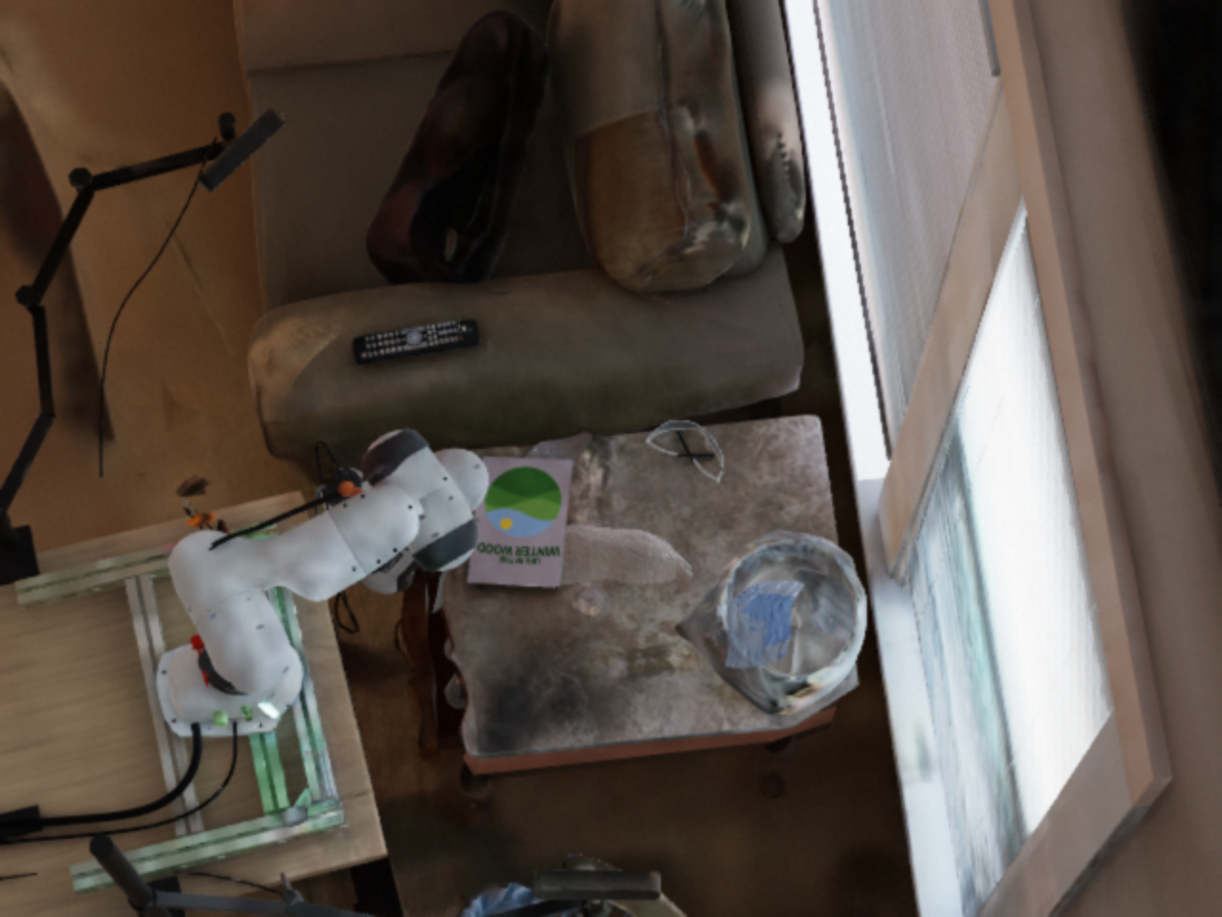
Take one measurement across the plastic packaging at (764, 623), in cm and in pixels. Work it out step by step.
Real size: about 10.1 cm
Endpoints: (727, 615), (790, 630)
Size in the image = sqrt((790 - 727)^2 + (630 - 615)^2) = 65 px
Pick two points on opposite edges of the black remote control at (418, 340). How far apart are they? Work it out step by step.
Real size: about 20.9 cm
Endpoints: (353, 351), (479, 331)
Size in the image = sqrt((479 - 353)^2 + (351 - 331)^2) = 128 px
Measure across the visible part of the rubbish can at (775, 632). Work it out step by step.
Real size: about 27.5 cm
Endpoints: (730, 687), (843, 552)
Size in the image = sqrt((843 - 730)^2 + (687 - 552)^2) = 176 px
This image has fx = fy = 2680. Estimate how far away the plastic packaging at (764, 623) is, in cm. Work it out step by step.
Depth = focal length * real size / size in the image = 2680 * 10.1 / 65 = 416.4 cm
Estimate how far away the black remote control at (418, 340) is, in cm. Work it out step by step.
Depth = focal length * real size / size in the image = 2680 * 20.9 / 128 = 437.6 cm
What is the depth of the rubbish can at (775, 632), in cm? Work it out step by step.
Depth = focal length * real size / size in the image = 2680 * 27.5 / 176 = 418.8 cm
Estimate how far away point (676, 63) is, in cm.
444.9
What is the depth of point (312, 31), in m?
4.947
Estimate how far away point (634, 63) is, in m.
4.484
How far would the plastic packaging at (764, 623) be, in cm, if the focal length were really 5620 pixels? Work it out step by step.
Depth = focal length * real size / size in the image = 5620 * 10.1 / 65 = 873.3 cm
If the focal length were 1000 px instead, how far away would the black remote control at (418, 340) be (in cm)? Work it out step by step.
Depth = focal length * real size / size in the image = 1000 * 20.9 / 128 = 163.3 cm
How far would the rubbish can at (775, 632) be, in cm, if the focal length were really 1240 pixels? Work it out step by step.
Depth = focal length * real size / size in the image = 1240 * 27.5 / 176 = 193.8 cm
